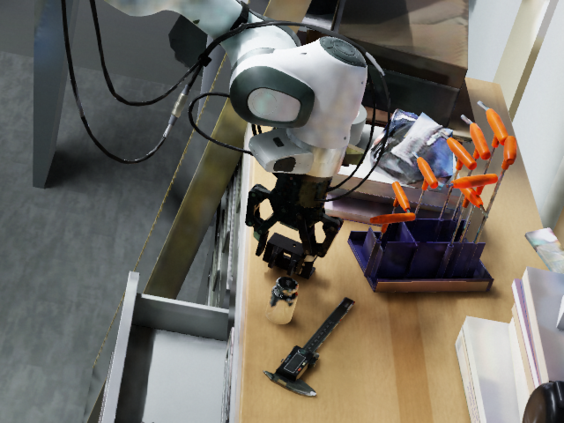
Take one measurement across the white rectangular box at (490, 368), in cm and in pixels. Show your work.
Real span ≈ 5.8 cm
Edge pixels: (470, 371), (512, 366)
Apparent span = √((512 - 470)² + (371 - 366)²) = 42 px
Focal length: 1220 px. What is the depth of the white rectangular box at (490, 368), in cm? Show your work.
Distance = focal length · real span / apparent span = 1220 · 5.8 / 42 = 168.5 cm
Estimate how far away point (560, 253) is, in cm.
201.5
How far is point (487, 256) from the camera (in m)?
1.972
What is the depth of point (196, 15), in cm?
165.2
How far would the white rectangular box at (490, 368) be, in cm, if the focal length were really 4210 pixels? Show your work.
Distance = focal length · real span / apparent span = 4210 · 5.8 / 42 = 581.4 cm
